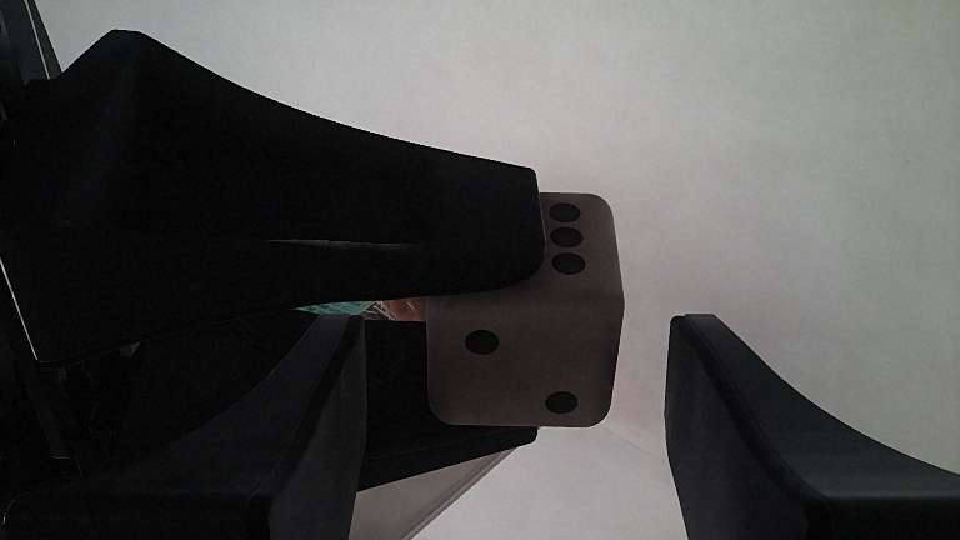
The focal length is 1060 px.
[INFO] the spot at <945, 438> L/R of the jaws: right
[INFO] the spot at <716, 293> vs the spot at <759, 13> nearest fingers: the spot at <759, 13>
[INFO] approach-axis distance from the gripper tips to the spot at <945, 438>: 111 mm
[INFO] Wrist image vertical direction from the gripper's centerline for the spot at <945, 438>: down
